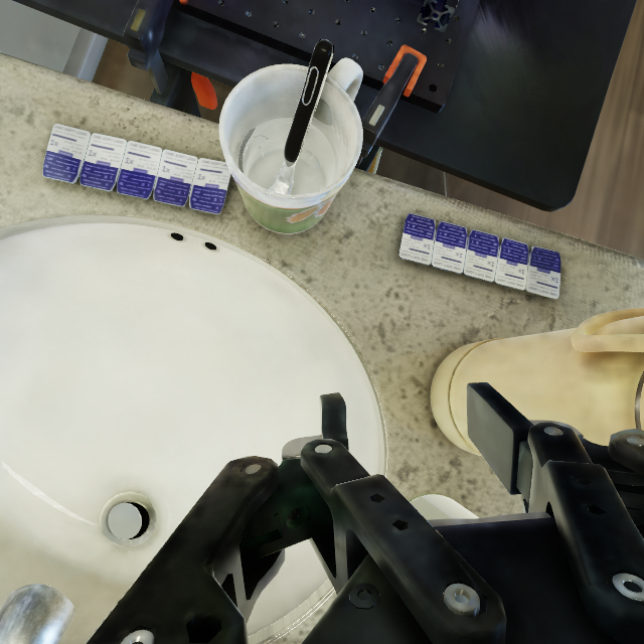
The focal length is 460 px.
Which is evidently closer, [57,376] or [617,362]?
[617,362]

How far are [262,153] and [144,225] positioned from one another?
0.463 feet

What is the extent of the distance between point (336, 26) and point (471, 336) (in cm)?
30.6

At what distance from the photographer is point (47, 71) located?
388 mm

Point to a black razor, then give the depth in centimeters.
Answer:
(314, 72), 28.7 centimeters

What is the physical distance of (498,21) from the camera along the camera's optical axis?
0.45 meters

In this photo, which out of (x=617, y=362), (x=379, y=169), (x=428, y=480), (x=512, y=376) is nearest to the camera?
(x=617, y=362)

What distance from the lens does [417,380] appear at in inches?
15.48

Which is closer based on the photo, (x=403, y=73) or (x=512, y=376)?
(x=512, y=376)

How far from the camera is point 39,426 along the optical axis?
479mm

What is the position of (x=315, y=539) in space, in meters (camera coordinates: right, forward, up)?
(-0.002, 0.117, -0.056)

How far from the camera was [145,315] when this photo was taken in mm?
485

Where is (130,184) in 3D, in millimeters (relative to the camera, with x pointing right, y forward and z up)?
(-157, 375, 113)

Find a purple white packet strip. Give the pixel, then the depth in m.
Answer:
(539, 268), 0.409 m

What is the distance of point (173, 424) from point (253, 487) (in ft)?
1.40

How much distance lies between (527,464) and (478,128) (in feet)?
1.28

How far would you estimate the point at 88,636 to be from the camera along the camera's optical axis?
38.2 centimetres

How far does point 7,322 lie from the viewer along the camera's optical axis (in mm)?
448

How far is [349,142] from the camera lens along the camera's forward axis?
1.042ft
